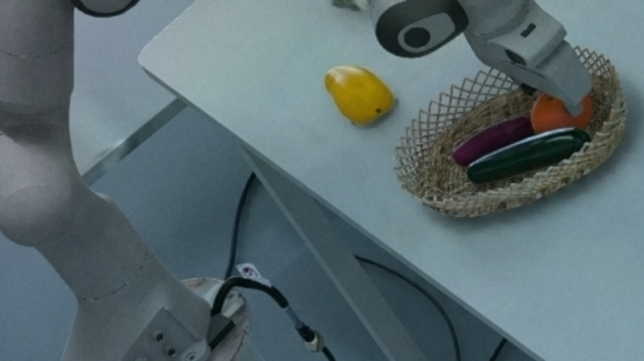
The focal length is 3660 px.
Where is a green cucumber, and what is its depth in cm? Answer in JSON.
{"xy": [514, 158], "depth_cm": 448.9}
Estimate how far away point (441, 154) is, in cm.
460.0
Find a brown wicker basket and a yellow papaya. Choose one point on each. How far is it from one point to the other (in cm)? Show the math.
Brown wicker basket: pixel (521, 188), depth: about 443.6 cm
Yellow papaya: pixel (364, 102), depth: about 472.0 cm
Difference across the image: about 23.6 cm
Depth difference = 472.0 - 443.6 = 28.4 cm
Straight-line distance = sqrt(difference across the image^2 + depth difference^2) = sqrt(23.6^2 + 28.4^2) = 36.9 cm
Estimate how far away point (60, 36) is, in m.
4.273
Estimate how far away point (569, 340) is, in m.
4.295
